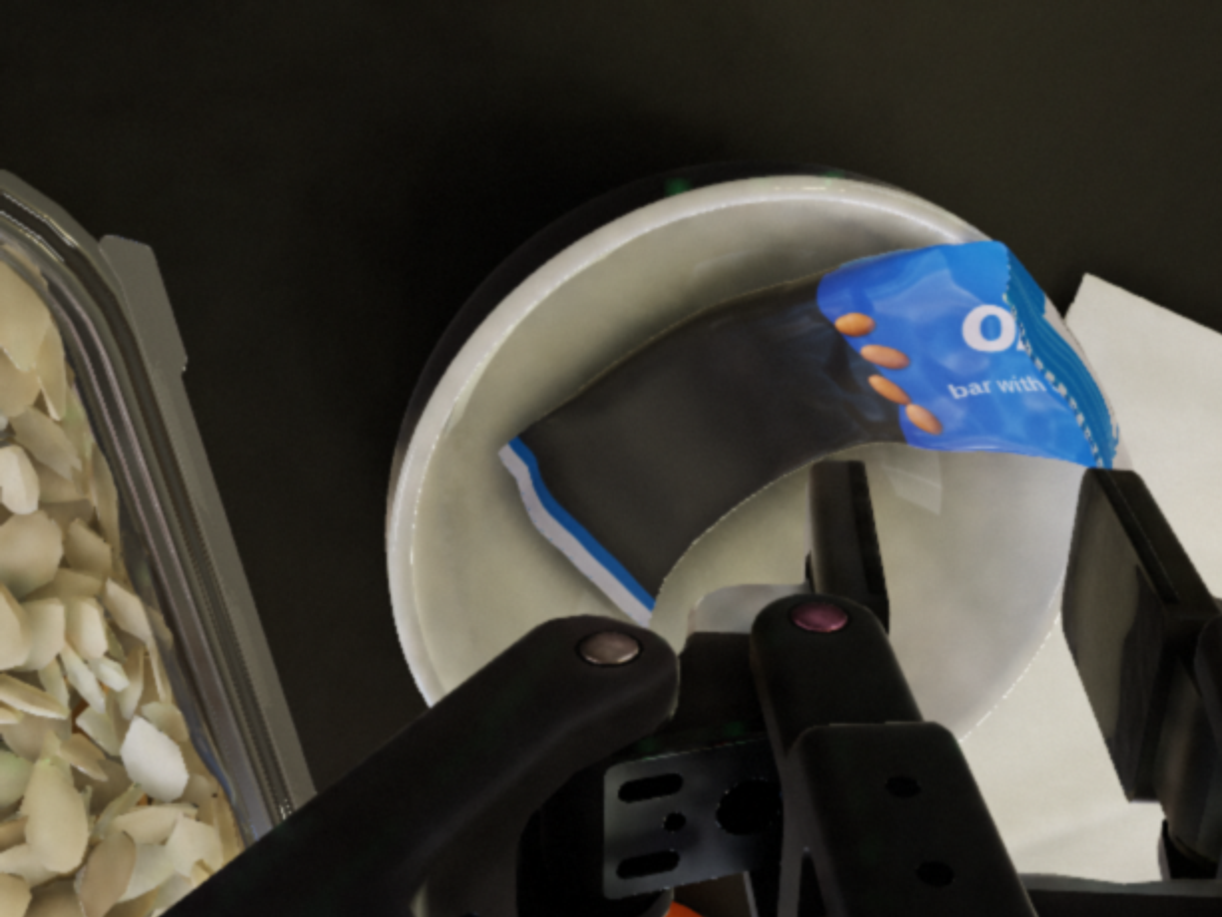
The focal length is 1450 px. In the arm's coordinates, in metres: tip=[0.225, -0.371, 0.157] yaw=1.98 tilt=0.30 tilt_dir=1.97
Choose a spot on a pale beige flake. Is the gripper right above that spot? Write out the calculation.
Pale beige flake: at (114, 788)
Spot straight below the gripper: (722, 283)
Gap right in the image ≈ -0.109 m
Gap up in the image ≈ -0.076 m
Image right, in the arm's axes = (cos(yaw), sin(yaw)) = (cos(1.98), sin(1.98)) = (-0.398, 0.917)
Image up, in the arm's axes = (-sin(yaw), cos(yaw)) = (-0.917, -0.398)
Move = gap right × image right + gap up × image up = -0.109 × (-0.398, 0.917) + (-0.076) × (-0.917, -0.398) = (0.113, -0.070) m
Target = tip + move = (0.225, -0.371) + (0.113, -0.070) = (0.338, -0.441) m
Distance to move = √(0.113² + (-0.070)²) = 0.133 m
Lined up (within 0.02 m)? 0.133 ≥ 0.02, so no
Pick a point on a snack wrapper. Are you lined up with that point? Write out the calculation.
Snack wrapper: at (993, 335)
Spot straight below the gripper: (722, 283)
Gap right in the image ≈ 0.031 m
Gap up in the image ≈ 0.004 m
Image right, in the arm's axes = (cos(yaw), sin(yaw)) = (cos(1.98), sin(1.98)) = (-0.398, 0.917)
Image up, in the arm's axes = (-sin(yaw), cos(yaw)) = (-0.917, -0.398)
Move = gap right × image right + gap up × image up = 0.031 × (-0.398, 0.917) + 0.004 × (-0.917, -0.398) = (-0.016, 0.027) m
Target = tip + move = (0.225, -0.371) + (-0.016, 0.027) = (0.209, -0.344) m
Distance to move = √((-0.016)² + 0.027²) = 0.031 m
Lined up (within 0.02 m)? 0.031 ≥ 0.02, so no
